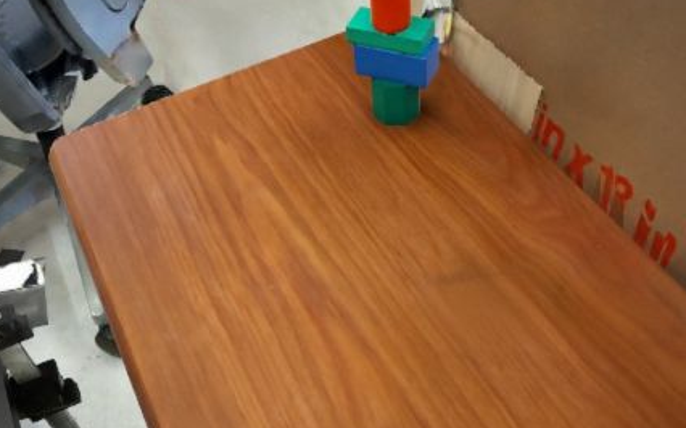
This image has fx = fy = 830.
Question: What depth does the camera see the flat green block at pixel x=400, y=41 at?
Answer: 61.4 cm

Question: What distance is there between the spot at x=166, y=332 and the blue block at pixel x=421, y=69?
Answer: 26.7 cm

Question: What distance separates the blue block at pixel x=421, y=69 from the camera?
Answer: 62.4 cm

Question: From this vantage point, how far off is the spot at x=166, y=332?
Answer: 55.2 cm

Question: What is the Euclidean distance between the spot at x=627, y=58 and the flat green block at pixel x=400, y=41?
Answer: 15.9 cm

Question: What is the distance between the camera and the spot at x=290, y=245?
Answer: 59.5 cm

